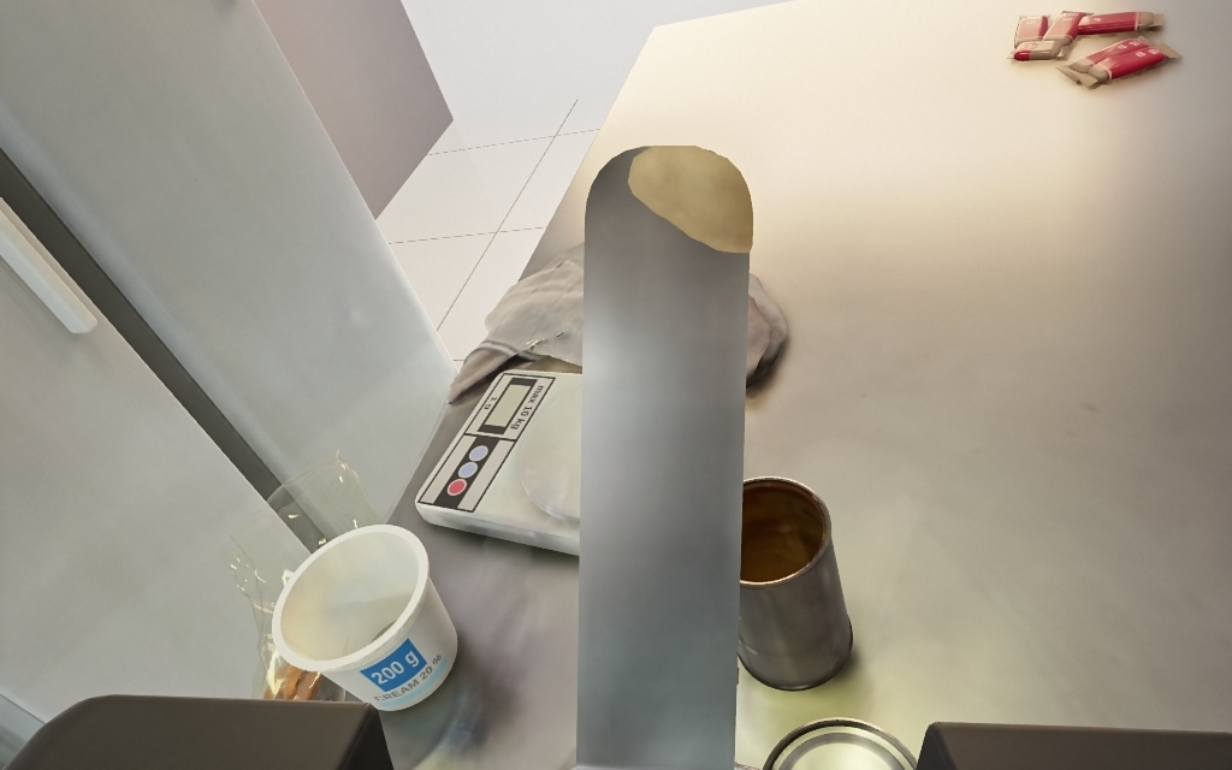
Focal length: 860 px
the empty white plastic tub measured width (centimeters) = 11.2
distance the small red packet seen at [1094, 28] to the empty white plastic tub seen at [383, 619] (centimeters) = 87.7
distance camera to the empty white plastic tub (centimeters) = 58.1
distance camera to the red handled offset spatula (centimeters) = 14.3
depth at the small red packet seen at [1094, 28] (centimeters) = 87.6
